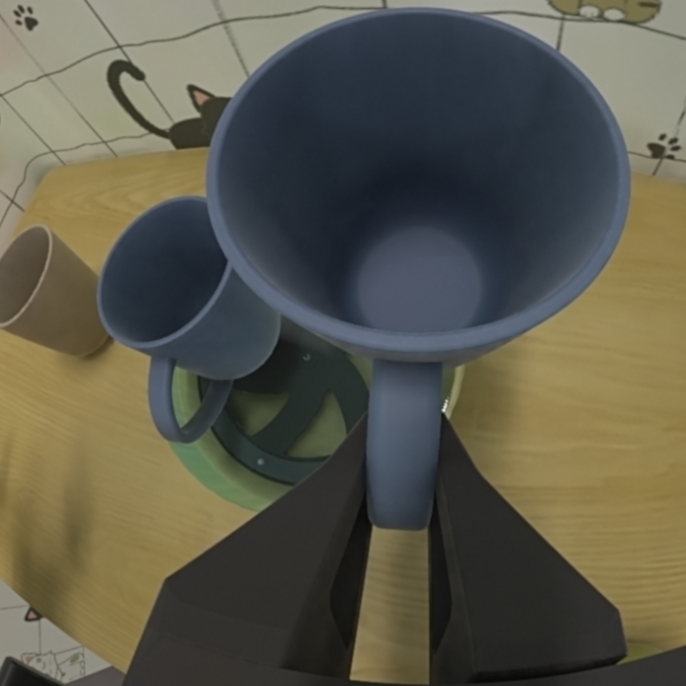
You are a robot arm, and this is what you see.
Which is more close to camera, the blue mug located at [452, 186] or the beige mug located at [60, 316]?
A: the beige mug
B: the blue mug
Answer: B
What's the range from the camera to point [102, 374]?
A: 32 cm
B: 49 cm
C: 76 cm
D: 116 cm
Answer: A
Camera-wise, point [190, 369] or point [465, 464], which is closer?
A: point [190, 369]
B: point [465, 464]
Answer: B
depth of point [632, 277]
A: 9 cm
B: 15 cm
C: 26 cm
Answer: C
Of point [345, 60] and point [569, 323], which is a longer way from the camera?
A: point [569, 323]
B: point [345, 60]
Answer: A
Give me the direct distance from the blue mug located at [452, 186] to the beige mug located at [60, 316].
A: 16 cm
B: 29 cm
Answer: B
